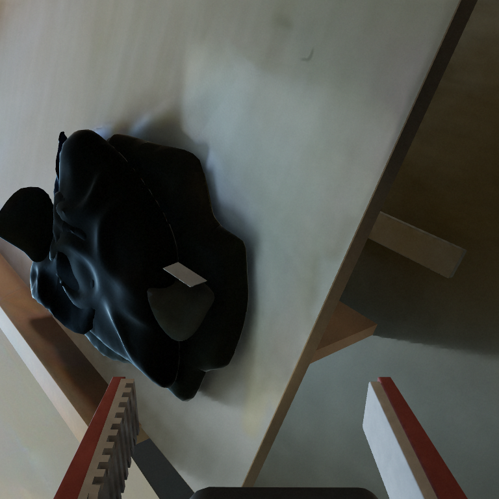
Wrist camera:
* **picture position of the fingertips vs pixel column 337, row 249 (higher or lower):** Lower
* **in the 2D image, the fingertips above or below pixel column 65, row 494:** Above
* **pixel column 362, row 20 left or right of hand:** Right
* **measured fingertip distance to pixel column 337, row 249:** 241mm
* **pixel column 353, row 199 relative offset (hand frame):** Right 92mm, up 4mm, forward 228mm
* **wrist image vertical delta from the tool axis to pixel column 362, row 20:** Up 135mm
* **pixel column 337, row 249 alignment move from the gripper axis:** Right 82mm, down 37mm
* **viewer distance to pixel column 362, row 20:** 333mm
